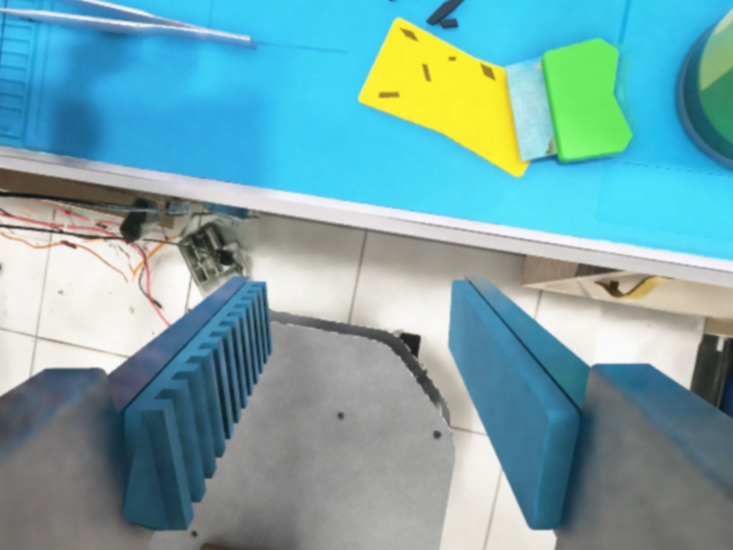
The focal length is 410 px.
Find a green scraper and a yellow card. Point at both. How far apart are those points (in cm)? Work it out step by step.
Green scraper: pixel (584, 123), depth ≈ 15.5 cm
Yellow card: pixel (400, 85), depth ≈ 16.9 cm
Offset across the image ≈ 7.2 cm
Depth offset = 16.9 − 15.5 = 1.4 cm
Distance = √(offset across the image² + depth offset²) = √(7.2² + 1.4²) = 7.3 cm
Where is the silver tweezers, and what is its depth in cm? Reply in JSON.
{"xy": [232, 40], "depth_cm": 17.4}
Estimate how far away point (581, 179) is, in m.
0.162
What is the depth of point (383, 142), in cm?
17.2
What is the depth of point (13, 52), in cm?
19.6
